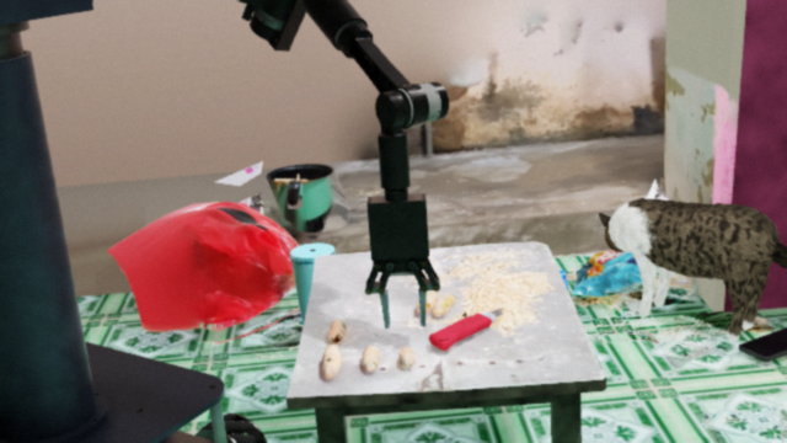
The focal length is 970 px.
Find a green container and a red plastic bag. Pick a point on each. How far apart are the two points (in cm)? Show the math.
Green container: at (326, 204), depth ≈ 283.1 cm
Red plastic bag: at (209, 286), depth ≈ 238.9 cm
Difference in the image plane ≈ 33.1 cm
Depth difference = 283.1 - 238.9 = 44.2 cm
Total distance = sqrt(difference in the image plane^2 + depth difference^2) = sqrt(33.1^2 + 44.2^2) = 55.2 cm
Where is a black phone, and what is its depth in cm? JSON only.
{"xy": [770, 347], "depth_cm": 213.9}
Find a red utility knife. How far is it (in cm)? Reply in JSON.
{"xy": [456, 331], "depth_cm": 163.9}
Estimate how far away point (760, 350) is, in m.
2.131
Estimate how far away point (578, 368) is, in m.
1.534
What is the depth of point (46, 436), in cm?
145.1
